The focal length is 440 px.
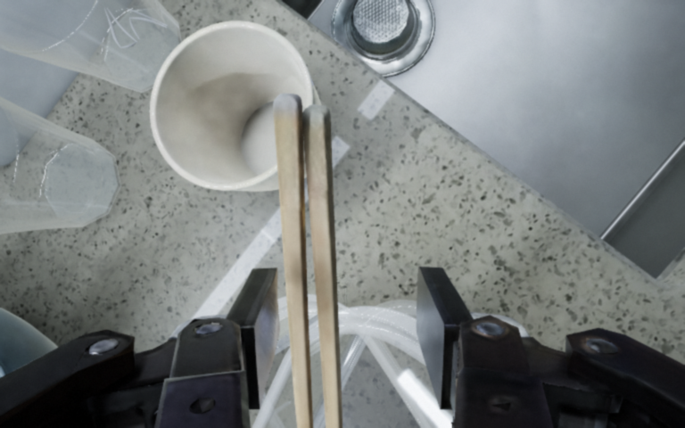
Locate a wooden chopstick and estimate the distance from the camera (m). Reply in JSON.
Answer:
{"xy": [292, 243], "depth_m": 0.135}

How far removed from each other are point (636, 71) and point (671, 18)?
0.198ft

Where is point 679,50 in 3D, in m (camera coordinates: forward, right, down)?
(0.425, 0.324, -0.157)

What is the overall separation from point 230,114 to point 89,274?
0.173 meters

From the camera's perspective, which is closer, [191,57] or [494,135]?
[191,57]

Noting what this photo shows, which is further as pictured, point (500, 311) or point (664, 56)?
point (664, 56)

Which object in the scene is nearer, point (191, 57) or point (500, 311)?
point (191, 57)

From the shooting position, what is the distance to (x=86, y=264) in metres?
0.348

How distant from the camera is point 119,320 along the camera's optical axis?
341 mm

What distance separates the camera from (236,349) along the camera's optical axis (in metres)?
0.079

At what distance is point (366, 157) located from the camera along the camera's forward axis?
314mm

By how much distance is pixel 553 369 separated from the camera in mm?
83

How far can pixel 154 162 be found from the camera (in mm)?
343

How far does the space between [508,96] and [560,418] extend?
1.383 feet

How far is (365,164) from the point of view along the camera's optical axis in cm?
31.4

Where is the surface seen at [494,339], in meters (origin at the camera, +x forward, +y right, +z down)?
(0.083, 0.029, 0.024)

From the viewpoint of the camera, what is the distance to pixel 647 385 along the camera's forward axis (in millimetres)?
69

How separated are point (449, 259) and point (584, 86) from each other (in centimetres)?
26.9
